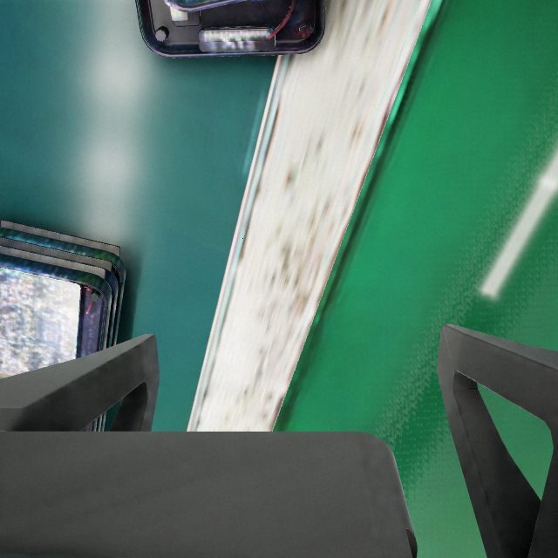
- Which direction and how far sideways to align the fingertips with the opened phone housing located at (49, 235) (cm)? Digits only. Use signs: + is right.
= -9.3
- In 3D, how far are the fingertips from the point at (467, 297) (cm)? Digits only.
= 11.4
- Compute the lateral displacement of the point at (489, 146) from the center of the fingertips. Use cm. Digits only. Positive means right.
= 6.9
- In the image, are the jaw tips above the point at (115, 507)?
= yes
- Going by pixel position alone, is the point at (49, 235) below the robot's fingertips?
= no
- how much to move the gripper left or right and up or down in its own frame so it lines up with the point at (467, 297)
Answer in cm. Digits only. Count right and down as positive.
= 7.3, 2.5
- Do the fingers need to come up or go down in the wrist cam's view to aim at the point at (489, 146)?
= up
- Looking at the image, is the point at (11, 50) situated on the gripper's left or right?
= left
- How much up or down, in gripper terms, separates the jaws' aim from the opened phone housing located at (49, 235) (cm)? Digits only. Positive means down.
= -0.4
